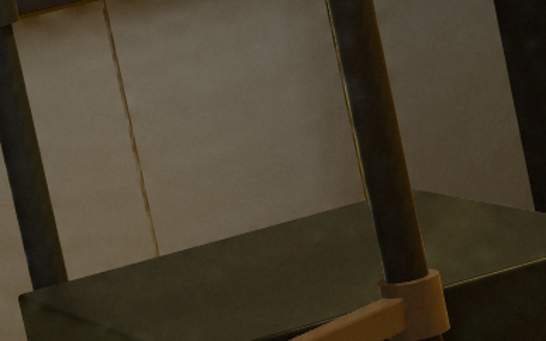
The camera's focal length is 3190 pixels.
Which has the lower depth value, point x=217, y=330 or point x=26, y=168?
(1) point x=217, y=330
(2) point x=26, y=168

1

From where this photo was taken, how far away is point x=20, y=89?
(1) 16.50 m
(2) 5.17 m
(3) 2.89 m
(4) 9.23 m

3

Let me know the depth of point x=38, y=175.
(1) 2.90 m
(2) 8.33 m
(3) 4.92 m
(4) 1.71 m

1

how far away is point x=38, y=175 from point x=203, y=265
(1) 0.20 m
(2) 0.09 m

1

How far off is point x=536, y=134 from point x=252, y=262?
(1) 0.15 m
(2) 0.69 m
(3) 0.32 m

3

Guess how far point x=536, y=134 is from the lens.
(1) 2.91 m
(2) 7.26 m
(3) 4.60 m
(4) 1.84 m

1

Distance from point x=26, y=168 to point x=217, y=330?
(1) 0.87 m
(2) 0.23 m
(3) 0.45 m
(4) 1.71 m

3

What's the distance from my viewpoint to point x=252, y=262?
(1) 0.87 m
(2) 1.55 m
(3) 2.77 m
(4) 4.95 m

3

